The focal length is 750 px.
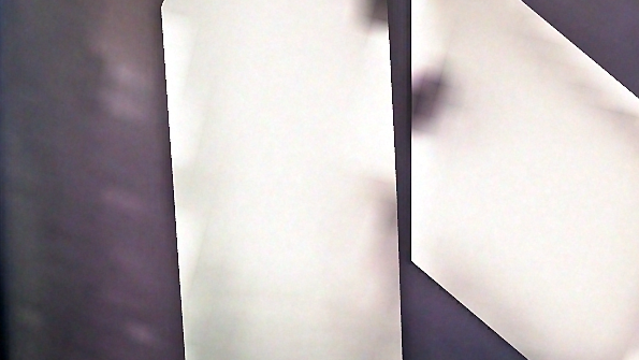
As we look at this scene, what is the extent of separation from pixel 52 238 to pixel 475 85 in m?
0.068

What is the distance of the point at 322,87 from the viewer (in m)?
0.105

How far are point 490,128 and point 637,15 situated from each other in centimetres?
2.6

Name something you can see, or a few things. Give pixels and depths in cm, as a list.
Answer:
- paper scrap (623, 220): 11.4 cm

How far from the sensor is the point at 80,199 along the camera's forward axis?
113 mm

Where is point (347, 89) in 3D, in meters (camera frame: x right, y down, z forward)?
(0.004, -0.013, 0.106)

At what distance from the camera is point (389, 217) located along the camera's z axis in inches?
4.38

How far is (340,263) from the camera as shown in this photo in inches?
4.45

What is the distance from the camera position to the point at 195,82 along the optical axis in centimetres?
10.5

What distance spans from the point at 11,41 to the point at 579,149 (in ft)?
0.275

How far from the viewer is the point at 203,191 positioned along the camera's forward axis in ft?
0.358

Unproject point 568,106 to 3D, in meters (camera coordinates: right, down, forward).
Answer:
(0.036, -0.011, 0.109)

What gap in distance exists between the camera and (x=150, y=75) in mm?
108

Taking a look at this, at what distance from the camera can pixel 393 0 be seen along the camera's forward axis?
4.17 inches
